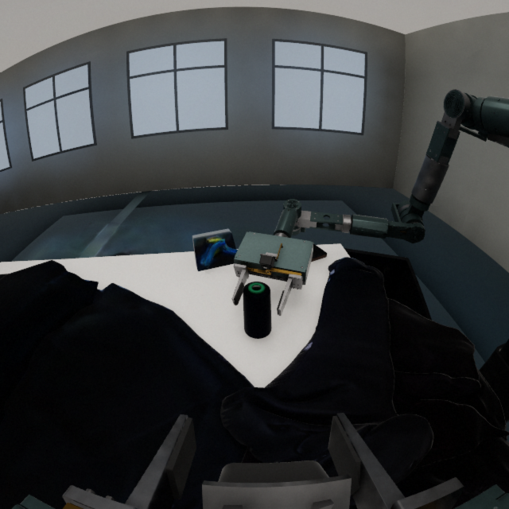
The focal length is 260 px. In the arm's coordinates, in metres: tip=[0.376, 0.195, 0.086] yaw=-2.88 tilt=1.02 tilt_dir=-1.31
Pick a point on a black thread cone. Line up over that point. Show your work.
Black thread cone: pixel (257, 329)
Spot straight below the gripper: (258, 480)
Error right in the image ≈ 0.001 m
Error up in the image ≈ 0.285 m
Image right, in the arm's axes = (cos(yaw), sin(yaw)) = (cos(-2.88), sin(-2.88)) = (-0.966, -0.259)
Image up, in the arm's axes = (-sin(yaw), cos(yaw)) = (0.259, -0.966)
Move = error right × image right + error up × image up = 0.001 × (-0.966, -0.259) + 0.285 × (0.259, -0.966) = (0.073, -0.276) m
New position = tip + move = (0.376, 0.195) + (0.073, -0.276) = (0.449, -0.081) m
Distance to move = √(0.073² + (-0.276)²) = 0.285 m
Already lined up (within 0.02 m)? 0.285 ≥ 0.02, so no
